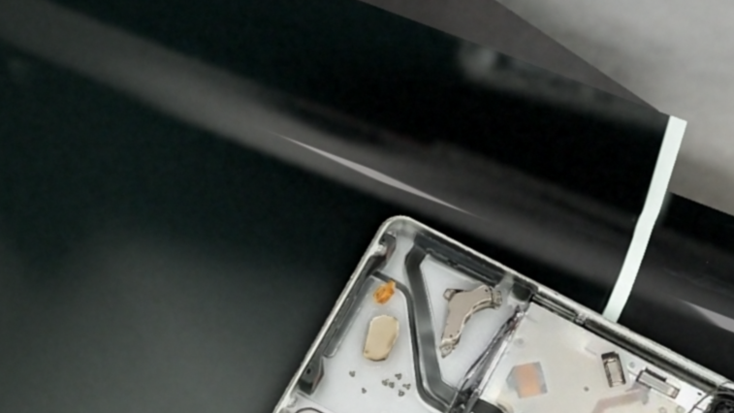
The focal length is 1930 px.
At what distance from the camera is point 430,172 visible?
1021mm

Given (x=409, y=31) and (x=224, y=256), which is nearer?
(x=409, y=31)

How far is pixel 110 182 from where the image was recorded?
1.034 meters

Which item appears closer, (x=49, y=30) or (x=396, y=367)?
(x=396, y=367)

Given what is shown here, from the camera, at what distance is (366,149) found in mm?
1027

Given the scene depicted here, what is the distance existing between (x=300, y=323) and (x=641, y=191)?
0.620ft

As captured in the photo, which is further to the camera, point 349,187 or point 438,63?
point 349,187

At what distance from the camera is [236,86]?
3.404 ft

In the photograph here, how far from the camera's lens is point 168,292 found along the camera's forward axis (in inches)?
39.88

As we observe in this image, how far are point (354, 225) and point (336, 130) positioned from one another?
52 millimetres

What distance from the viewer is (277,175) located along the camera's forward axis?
40.63 inches

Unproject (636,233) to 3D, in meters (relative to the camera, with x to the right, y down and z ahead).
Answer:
(0.140, 0.014, 0.998)

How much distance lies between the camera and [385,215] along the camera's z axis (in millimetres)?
1022

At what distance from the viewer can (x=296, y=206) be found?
3.366ft

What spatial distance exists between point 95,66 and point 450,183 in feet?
0.672

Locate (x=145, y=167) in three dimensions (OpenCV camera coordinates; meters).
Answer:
(-0.118, -0.021, 1.037)

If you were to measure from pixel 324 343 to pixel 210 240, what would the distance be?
87mm
